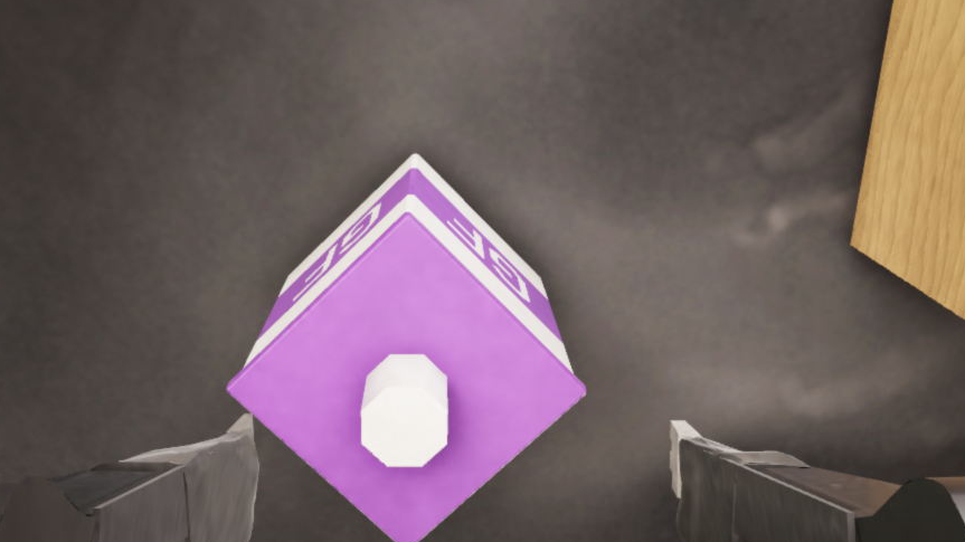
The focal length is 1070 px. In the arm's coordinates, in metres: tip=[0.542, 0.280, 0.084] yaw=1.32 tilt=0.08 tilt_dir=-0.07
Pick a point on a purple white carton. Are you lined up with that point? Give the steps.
Purple white carton: at (410, 427)
Spot straight below the gripper: (455, 342)
Error right in the image ≈ -0.008 m
Error up in the image ≈ -0.009 m
Image right, in the arm's axes = (cos(yaw), sin(yaw)) = (cos(1.32), sin(1.32)) = (0.248, 0.969)
Image up, in the arm's axes = (-sin(yaw), cos(yaw)) = (-0.969, 0.248)
Move = error right × image right + error up × image up = -0.008 × (0.248, 0.969) + (-0.009) × (-0.969, 0.248) = (0.007, -0.010) m
Goal = tip + move = (0.542, 0.280) + (0.007, -0.010) = (0.549, 0.270) m
Length of the move = √(0.007² + (-0.010)²) = 0.012 m
Lined up (within 0.02 m)? 0.012 < 0.02, so yes
